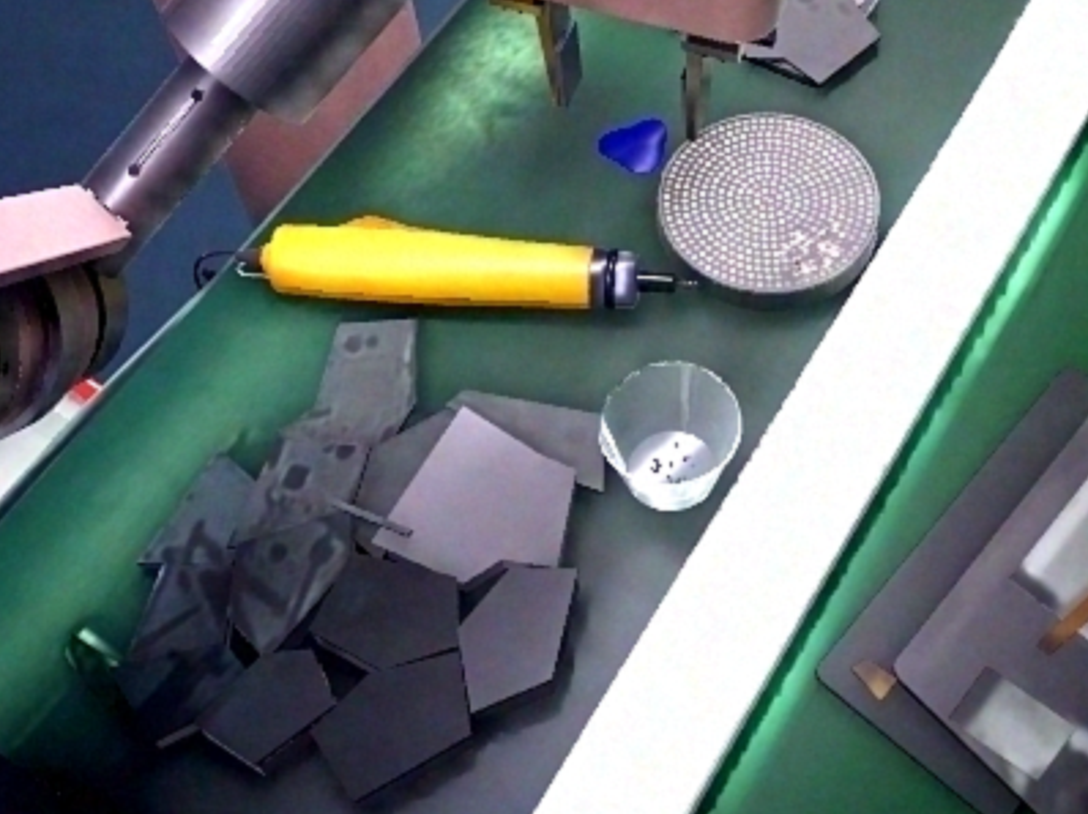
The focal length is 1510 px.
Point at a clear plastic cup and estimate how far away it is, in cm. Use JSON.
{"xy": [679, 408], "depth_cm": 71.4}
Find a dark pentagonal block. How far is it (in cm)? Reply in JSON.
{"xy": [414, 697], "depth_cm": 64.1}
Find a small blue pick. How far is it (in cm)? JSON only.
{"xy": [646, 135], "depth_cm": 83.0}
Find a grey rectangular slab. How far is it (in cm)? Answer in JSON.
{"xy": [1072, 648], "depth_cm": 65.2}
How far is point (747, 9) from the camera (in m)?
0.62
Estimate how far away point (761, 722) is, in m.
0.65
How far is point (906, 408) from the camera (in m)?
0.72
